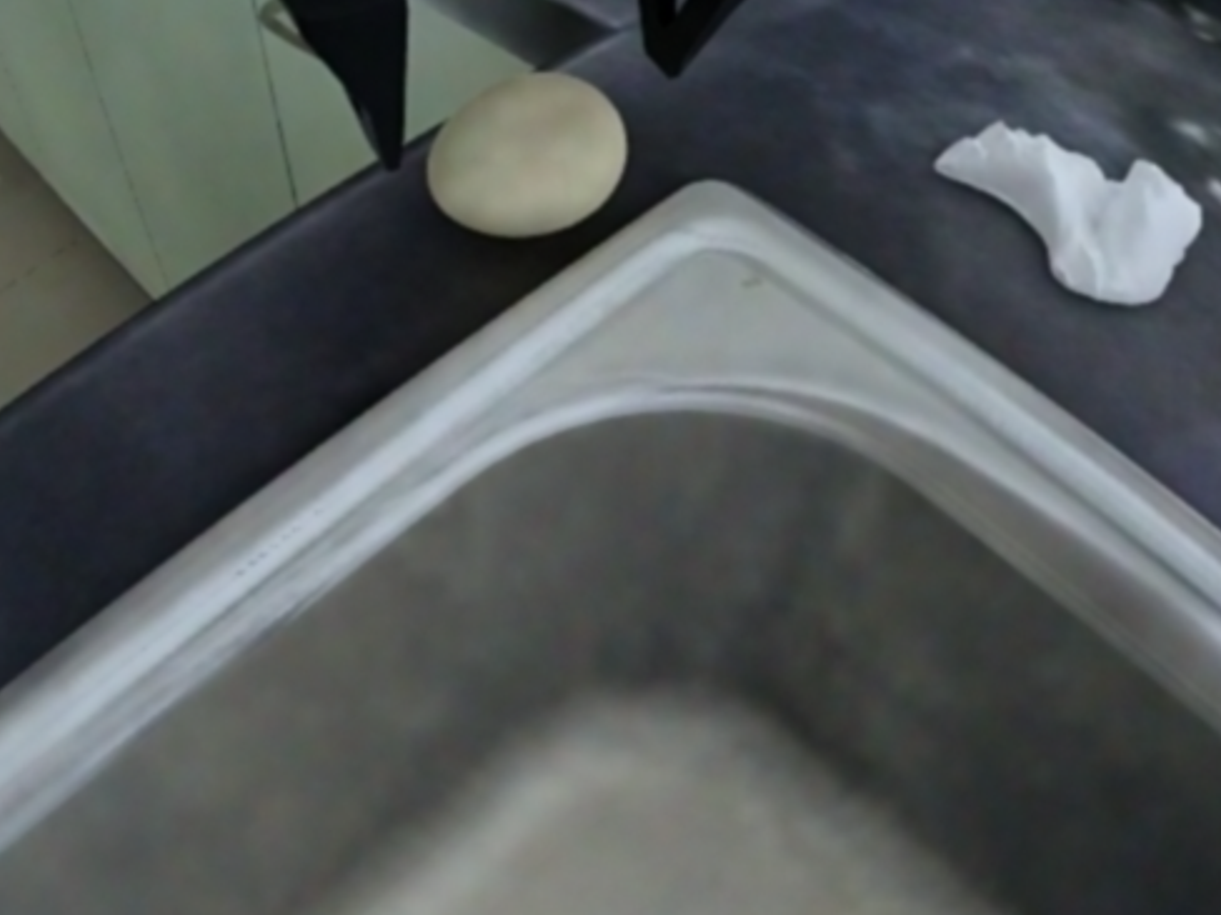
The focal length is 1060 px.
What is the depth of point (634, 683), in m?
0.357
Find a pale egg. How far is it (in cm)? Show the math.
Location: (494, 153)
Edge pixels: (430, 155), (625, 155)
Size in the image = 625 − 430 = 195 px
Real size ≈ 5.1 cm
Depth = focal length × real size / size in the image = 1060 × 5.1 / 195 = 27.7 cm
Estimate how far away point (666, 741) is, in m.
0.363
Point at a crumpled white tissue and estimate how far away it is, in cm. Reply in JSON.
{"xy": [1142, 238], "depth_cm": 27.5}
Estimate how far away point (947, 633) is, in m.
0.266
